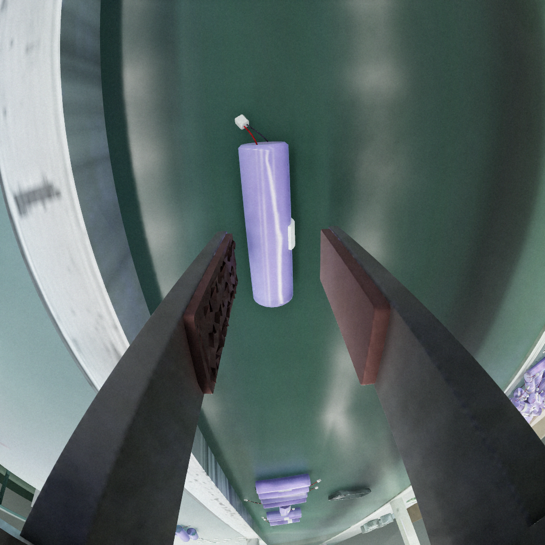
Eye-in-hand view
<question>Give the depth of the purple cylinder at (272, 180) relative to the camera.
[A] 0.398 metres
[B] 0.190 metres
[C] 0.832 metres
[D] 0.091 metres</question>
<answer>[D]</answer>
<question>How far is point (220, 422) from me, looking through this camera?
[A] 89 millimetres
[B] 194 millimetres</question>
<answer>[B]</answer>
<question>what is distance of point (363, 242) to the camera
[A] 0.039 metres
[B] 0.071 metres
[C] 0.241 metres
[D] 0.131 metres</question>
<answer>[D]</answer>
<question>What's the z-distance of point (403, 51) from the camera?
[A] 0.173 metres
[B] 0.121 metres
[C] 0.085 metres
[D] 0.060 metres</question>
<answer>[C]</answer>
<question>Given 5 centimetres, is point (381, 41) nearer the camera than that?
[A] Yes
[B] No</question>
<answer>[B]</answer>
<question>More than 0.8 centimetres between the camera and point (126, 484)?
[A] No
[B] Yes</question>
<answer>[B]</answer>
